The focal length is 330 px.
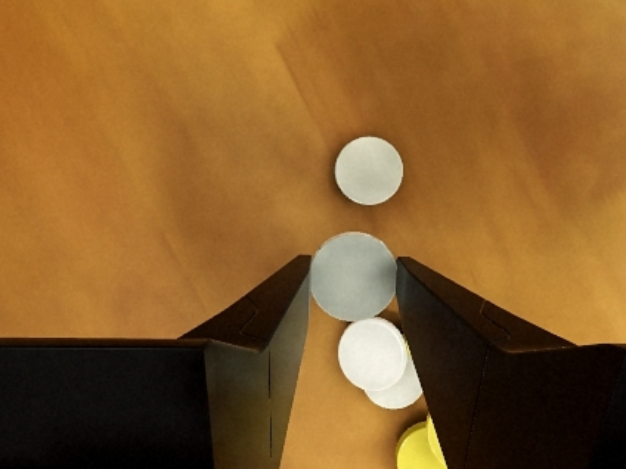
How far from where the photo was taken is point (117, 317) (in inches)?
6.01

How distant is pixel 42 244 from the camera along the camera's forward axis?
0.487ft

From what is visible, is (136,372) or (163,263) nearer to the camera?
(136,372)

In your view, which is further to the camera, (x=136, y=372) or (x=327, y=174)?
(x=327, y=174)

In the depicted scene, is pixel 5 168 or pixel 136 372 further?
pixel 5 168

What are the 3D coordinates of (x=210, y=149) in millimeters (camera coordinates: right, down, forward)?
(-42, -37, 140)

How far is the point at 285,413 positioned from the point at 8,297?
140mm

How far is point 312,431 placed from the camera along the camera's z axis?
0.519 ft

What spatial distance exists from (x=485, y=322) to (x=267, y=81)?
11.9 cm

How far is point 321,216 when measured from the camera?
5.61 inches

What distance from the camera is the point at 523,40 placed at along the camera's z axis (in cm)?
12.7

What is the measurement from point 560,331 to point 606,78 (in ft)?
0.372

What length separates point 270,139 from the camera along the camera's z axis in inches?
5.43

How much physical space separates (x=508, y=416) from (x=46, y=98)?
18.2 centimetres

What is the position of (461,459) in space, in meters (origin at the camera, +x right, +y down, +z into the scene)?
(0.029, 0.043, 0.069)

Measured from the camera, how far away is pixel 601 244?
0.140 metres

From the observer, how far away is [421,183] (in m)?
0.139
